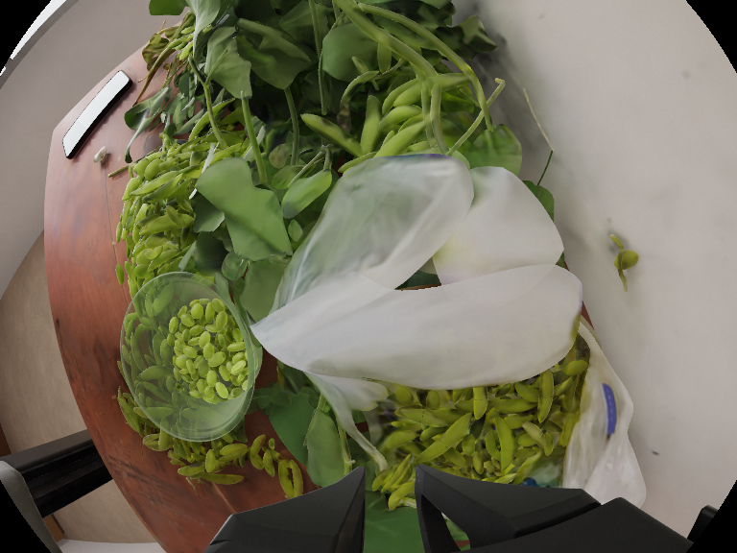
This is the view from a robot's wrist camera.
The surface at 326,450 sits 18 cm from the camera.
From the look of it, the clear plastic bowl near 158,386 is 17 cm from the camera.
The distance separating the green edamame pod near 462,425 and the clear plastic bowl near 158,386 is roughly 23 cm.
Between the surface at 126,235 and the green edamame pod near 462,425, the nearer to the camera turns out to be the green edamame pod near 462,425.
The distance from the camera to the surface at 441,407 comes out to 18 cm.
